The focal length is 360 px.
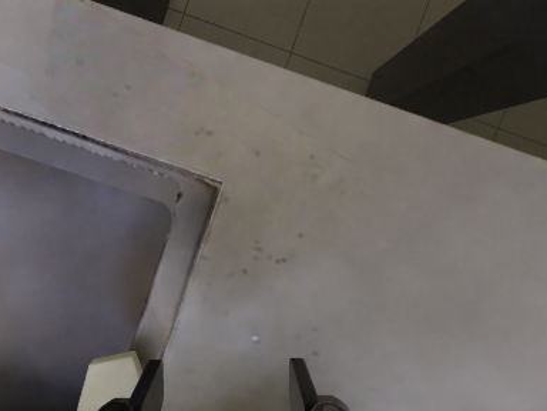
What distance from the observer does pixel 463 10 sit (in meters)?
0.605

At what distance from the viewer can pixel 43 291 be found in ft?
1.339

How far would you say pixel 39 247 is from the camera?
1.326 feet

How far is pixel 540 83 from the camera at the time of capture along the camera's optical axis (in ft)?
1.741

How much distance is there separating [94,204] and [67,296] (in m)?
0.116

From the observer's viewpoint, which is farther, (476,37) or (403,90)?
(403,90)

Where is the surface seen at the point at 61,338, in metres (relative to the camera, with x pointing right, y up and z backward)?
(-0.257, -0.162, -0.415)

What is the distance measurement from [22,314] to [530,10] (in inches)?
27.25

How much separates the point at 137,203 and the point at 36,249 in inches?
5.24

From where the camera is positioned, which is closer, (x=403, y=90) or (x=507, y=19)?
(x=507, y=19)

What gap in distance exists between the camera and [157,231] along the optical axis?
0.418 meters

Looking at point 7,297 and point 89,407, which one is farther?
point 7,297

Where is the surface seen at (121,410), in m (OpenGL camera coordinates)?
(-0.052, -0.070, -0.118)

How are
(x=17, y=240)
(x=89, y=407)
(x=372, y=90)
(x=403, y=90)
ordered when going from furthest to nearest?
(x=372, y=90) → (x=403, y=90) → (x=17, y=240) → (x=89, y=407)

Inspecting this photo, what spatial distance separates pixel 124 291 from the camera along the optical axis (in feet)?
1.375

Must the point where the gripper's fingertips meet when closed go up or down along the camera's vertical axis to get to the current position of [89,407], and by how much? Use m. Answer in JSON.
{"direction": "down", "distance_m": 0.038}

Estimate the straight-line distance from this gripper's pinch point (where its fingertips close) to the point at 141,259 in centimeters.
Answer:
28.2

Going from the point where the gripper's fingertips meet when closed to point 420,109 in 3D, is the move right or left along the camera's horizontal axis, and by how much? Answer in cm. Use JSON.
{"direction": "right", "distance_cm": 32.0}

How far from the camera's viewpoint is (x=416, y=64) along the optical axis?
2.355 ft

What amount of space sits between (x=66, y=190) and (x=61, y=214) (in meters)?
0.029

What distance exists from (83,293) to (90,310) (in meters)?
0.023

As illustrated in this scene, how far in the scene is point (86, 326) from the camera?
1.368ft

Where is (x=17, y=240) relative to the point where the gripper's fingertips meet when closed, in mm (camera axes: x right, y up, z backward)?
(-281, 38, -229)

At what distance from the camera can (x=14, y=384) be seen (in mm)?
412

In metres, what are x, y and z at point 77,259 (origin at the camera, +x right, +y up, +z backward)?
(-0.235, -0.064, -0.410)

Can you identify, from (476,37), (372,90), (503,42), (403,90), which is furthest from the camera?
(372,90)

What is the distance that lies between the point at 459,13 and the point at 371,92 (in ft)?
1.113
